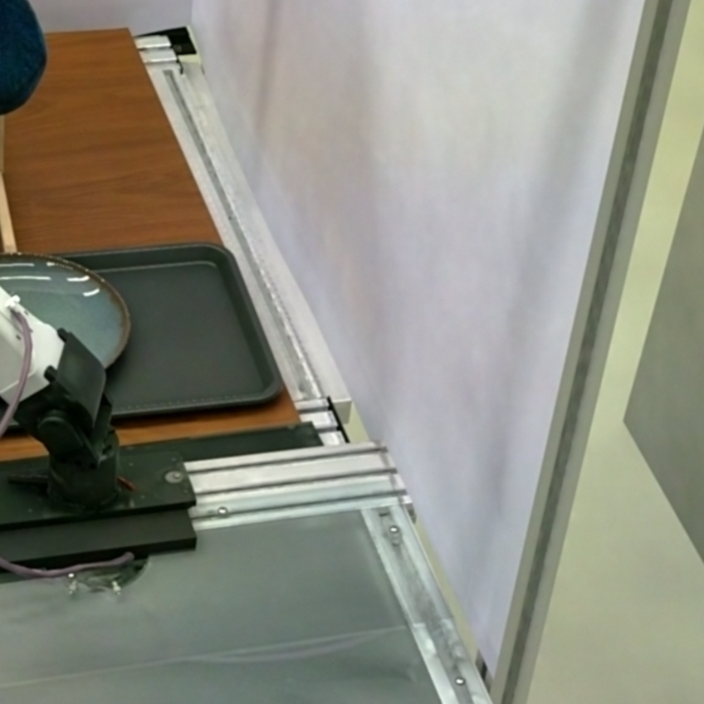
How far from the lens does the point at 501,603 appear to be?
210.7cm

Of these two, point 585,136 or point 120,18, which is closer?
point 585,136

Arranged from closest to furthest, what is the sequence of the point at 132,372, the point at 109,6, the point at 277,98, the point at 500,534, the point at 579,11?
the point at 579,11 → the point at 500,534 → the point at 132,372 → the point at 277,98 → the point at 109,6

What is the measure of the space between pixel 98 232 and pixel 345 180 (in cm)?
31.6

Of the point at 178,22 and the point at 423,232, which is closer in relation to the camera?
the point at 423,232

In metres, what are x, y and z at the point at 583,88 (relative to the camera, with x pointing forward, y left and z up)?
(1.820, -0.171, 0.195)

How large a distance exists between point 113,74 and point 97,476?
74.7 cm

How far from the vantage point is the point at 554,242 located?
190.7 cm

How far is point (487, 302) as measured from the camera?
6.757ft

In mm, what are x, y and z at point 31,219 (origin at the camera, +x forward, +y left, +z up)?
(2575, 336, 139)

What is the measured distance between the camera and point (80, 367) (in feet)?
7.07

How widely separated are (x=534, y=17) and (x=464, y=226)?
25.3 centimetres

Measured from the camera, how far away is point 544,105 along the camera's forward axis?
1895 millimetres

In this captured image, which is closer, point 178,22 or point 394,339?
point 394,339

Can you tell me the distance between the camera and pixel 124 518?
2223mm

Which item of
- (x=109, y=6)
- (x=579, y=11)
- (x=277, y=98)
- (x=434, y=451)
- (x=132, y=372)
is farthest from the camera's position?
(x=109, y=6)

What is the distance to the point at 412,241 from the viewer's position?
222.7cm

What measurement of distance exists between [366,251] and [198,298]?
22.8cm

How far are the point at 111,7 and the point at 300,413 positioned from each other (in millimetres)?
665

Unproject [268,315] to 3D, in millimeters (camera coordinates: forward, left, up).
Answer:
(2527, 86, 38)

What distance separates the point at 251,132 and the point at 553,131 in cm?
84.1

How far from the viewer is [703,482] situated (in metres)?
3.37

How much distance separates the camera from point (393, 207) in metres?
2.27
